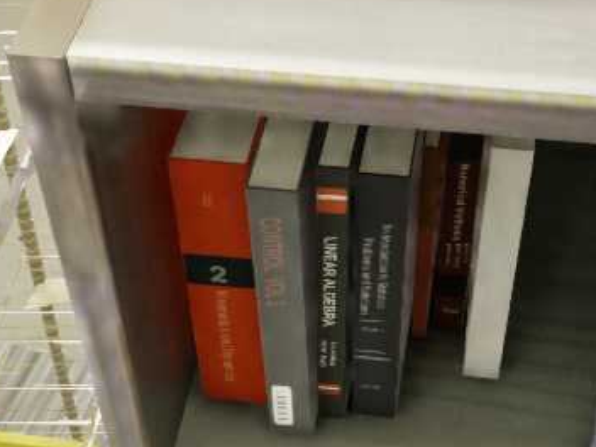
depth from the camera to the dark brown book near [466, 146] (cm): 72
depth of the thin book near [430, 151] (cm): 71
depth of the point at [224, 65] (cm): 49
